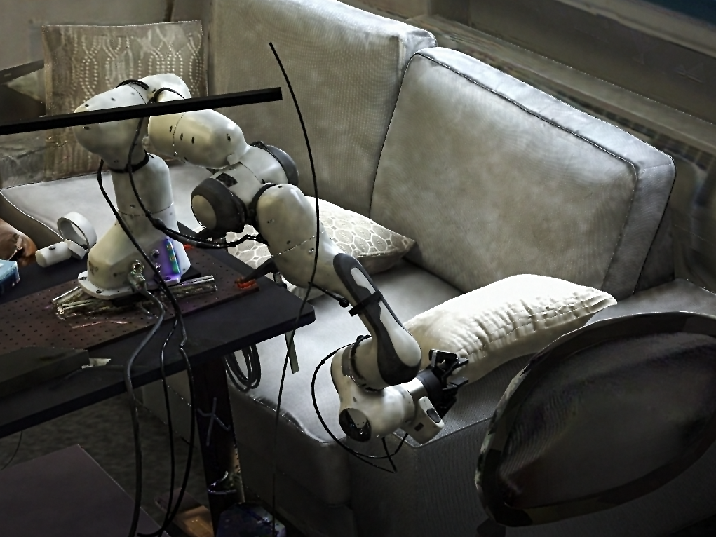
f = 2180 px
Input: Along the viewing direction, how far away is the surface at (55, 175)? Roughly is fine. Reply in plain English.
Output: Looks like 5.8 m.
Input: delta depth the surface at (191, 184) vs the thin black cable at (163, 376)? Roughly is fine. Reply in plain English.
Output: I'd say 1.8 m.
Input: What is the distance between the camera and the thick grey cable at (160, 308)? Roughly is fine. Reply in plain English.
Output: 4.2 m or so.
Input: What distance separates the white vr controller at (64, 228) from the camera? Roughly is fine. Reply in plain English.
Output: The white vr controller at (64, 228) sits about 4.6 m away.
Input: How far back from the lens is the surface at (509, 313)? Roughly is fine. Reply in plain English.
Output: Maybe 4.3 m.
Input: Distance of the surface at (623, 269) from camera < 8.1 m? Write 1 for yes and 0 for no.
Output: 1
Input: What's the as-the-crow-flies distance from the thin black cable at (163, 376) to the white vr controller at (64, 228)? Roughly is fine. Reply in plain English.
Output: It comes to 0.7 m.
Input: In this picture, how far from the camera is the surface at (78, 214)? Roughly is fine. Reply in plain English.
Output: The depth is 4.5 m.
